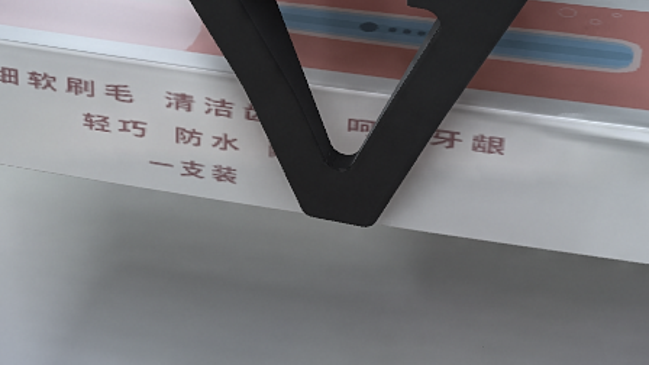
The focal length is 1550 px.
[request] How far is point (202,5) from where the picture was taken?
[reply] approximately 0.270 m
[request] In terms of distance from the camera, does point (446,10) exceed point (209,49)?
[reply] no
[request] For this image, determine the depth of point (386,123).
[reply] approximately 0.283 m
